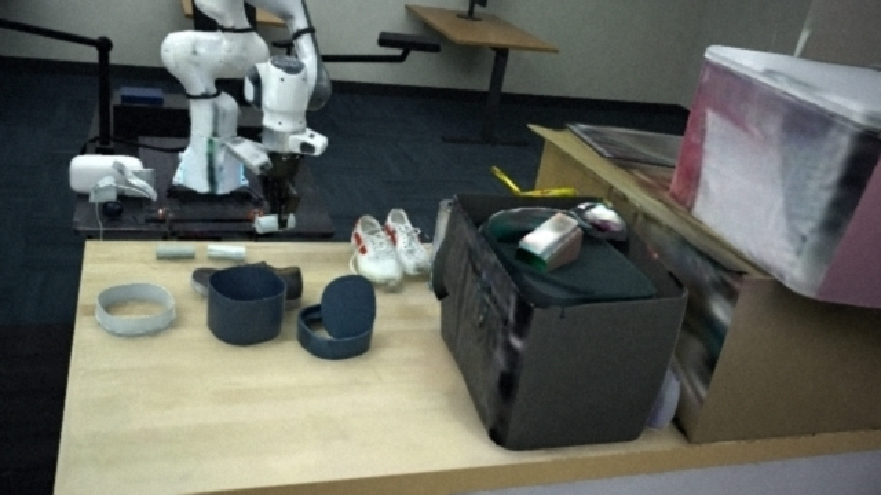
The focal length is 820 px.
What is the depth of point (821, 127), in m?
1.214
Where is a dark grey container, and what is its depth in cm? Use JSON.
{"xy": [614, 301], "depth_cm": 127.7}
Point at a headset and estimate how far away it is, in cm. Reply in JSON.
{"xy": [92, 175], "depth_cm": 198.7}
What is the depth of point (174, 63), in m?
1.886
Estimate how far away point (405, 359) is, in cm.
153.4
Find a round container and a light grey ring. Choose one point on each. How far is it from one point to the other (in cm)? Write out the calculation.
Round container: pixel (237, 310), depth ≈ 145.1 cm
Light grey ring: pixel (150, 289), depth ≈ 156.8 cm
Gap across the image ≈ 19.7 cm
Depth gap = 156.8 − 145.1 = 11.7 cm
Total distance = √(gap across the image² + depth gap²) = √(19.7² + 11.7²) = 22.9 cm
